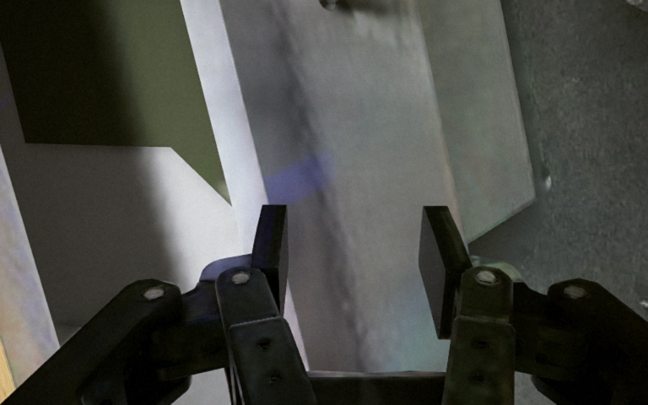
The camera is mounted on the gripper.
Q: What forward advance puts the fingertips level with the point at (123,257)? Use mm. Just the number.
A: 266
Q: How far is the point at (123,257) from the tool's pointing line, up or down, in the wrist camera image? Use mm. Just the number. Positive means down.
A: 173
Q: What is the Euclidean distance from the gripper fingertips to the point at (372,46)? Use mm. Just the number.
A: 106
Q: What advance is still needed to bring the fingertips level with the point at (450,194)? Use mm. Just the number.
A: 105
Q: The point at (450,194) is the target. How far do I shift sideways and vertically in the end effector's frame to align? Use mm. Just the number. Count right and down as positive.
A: [54, 37]
